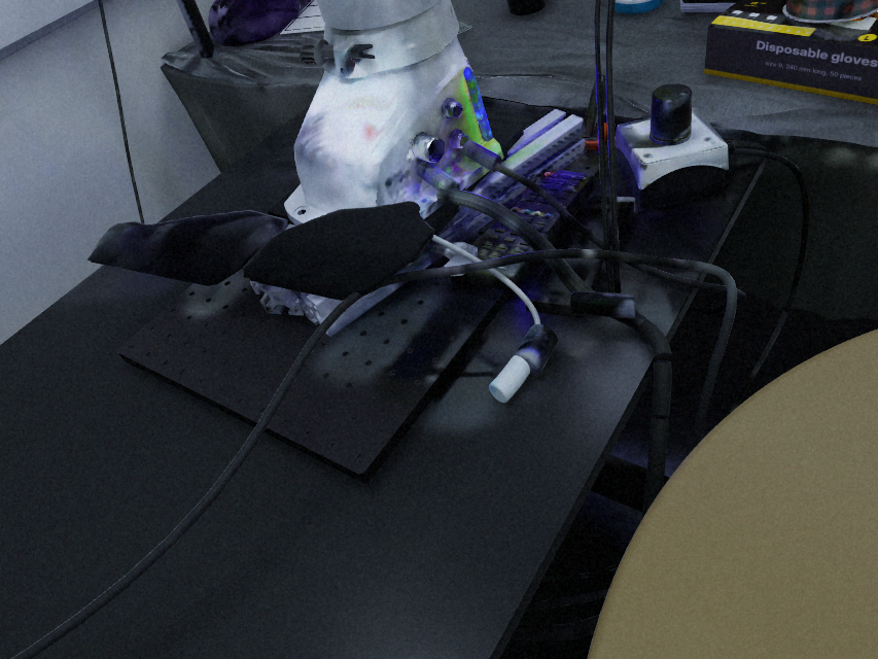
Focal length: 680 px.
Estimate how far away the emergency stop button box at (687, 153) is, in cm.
65.0
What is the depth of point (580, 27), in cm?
94.9
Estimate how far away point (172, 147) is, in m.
1.247
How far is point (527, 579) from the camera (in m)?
0.416
